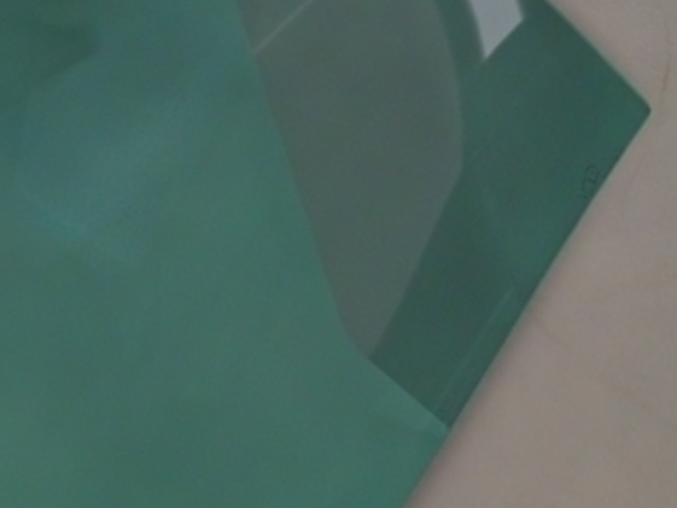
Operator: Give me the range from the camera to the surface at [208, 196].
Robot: 42.1 cm
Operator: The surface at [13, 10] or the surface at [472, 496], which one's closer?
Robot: The surface at [13, 10]
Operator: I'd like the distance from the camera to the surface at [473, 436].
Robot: 46.5 cm
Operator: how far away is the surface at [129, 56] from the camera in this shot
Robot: 41.6 cm
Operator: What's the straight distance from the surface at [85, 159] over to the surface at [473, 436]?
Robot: 18.1 cm
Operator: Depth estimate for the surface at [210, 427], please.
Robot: 41.2 cm
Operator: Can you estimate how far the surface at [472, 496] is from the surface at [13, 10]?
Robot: 24.6 cm
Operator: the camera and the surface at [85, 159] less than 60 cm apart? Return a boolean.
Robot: True
